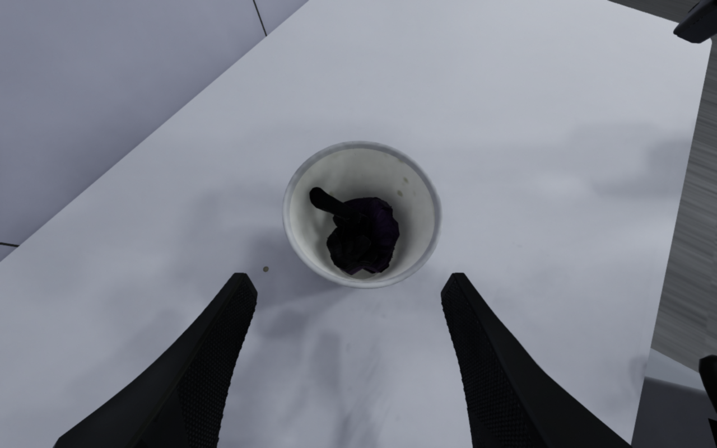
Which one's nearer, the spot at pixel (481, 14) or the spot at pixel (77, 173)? the spot at pixel (77, 173)
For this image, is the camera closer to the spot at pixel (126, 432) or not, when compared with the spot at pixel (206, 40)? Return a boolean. true
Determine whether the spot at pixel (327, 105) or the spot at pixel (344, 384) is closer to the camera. the spot at pixel (344, 384)
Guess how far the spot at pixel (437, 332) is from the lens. 21.0 cm
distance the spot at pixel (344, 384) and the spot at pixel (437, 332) 9.4 cm
